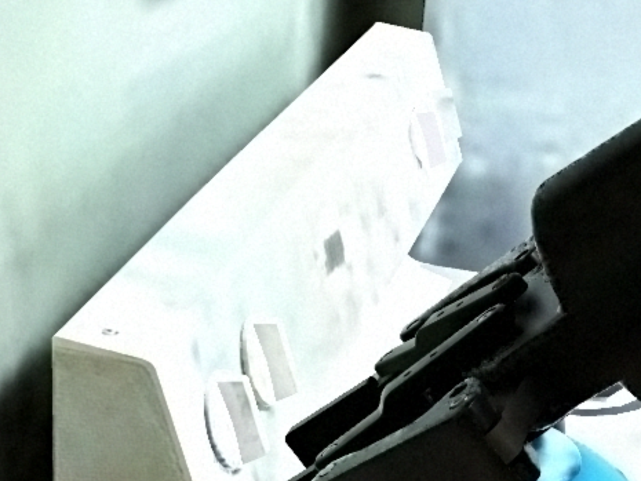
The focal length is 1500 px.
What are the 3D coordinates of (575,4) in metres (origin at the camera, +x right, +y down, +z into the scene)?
(0.250, -0.231, 1.477)

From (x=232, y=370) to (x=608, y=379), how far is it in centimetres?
49.2

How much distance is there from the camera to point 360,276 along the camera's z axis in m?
1.117

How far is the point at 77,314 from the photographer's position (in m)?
0.794

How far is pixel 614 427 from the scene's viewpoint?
1.243 m

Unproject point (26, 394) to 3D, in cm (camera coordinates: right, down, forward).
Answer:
(-18.9, 9.9, 95.8)

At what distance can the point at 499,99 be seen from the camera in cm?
152.8

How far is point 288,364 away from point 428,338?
44.0 centimetres

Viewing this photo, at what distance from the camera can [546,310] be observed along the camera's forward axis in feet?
1.307

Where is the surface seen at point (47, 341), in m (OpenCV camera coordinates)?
(-0.179, 0.066, 0.978)

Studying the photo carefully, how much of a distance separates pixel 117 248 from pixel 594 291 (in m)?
0.738

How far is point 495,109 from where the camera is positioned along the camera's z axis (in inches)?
60.34

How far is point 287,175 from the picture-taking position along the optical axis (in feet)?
3.401

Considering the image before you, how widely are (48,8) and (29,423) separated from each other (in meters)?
0.270

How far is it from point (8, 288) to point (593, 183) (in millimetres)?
580

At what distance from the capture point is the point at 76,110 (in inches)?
37.94

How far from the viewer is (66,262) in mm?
989

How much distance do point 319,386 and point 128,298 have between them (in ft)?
0.686
